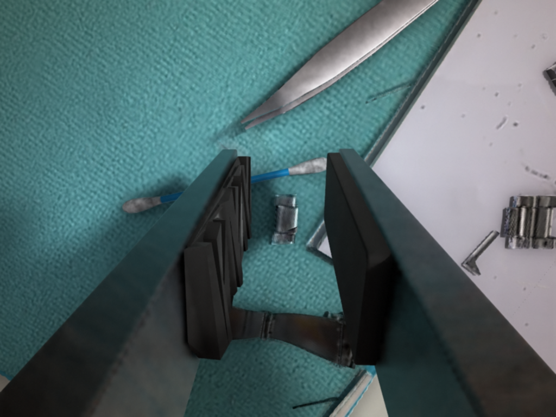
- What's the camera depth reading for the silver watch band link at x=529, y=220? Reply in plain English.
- Along the camera's viewing axis, the silver watch band link at x=529, y=220 is 10.7 cm out.
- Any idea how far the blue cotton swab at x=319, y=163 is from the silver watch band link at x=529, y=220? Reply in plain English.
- The blue cotton swab at x=319, y=163 and the silver watch band link at x=529, y=220 are 7.1 cm apart.
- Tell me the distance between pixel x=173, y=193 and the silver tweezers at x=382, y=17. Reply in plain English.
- Pixel x=173, y=193 and the silver tweezers at x=382, y=17 sit about 9.1 cm from each other.
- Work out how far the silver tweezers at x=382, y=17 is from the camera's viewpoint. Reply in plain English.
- Measured from the camera, the silver tweezers at x=382, y=17 is 10.2 cm away.
